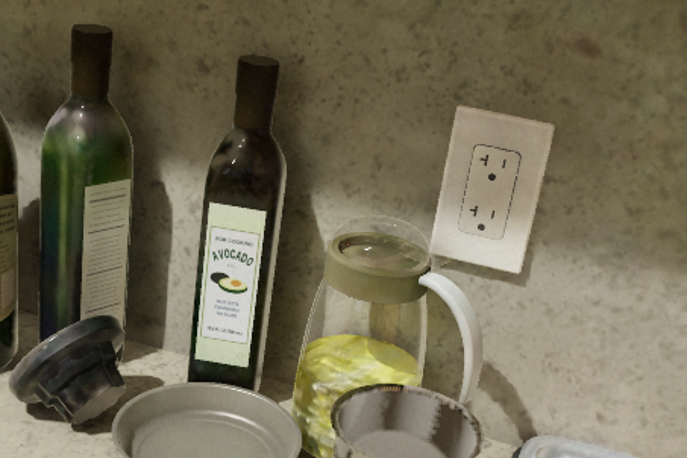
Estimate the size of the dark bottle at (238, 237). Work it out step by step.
Actual span ~ 20.0 cm
Edges: (220, 383), (252, 129)
Apparent span = sqrt((252 - 220)**2 + (383 - 129)**2) = 256 px
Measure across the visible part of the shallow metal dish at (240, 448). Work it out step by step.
Actual span ~ 12.9 cm
Edges: (115, 446), (301, 446)
Apparent span = 301 - 115 = 186 px
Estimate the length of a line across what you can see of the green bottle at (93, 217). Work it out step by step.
Actual span ~ 6.9 cm
Edges: (39, 217), (130, 218)
Apparent span = sqrt((130 - 39)**2 + (218 - 217)**2) = 91 px
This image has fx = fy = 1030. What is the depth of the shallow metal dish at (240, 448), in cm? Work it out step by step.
Depth = focal length * actual span / apparent span = 1030 * 12.9 / 186 = 71.4 cm
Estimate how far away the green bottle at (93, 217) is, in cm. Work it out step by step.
Depth = focal length * actual span / apparent span = 1030 * 6.9 / 91 = 78.1 cm
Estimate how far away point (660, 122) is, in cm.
69.8
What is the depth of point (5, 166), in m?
0.747
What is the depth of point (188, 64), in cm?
77.9
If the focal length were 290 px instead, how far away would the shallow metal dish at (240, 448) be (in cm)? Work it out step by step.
Depth = focal length * actual span / apparent span = 290 * 12.9 / 186 = 20.1 cm
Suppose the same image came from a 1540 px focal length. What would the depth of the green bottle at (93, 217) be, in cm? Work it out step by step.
Depth = focal length * actual span / apparent span = 1540 * 6.9 / 91 = 116.8 cm
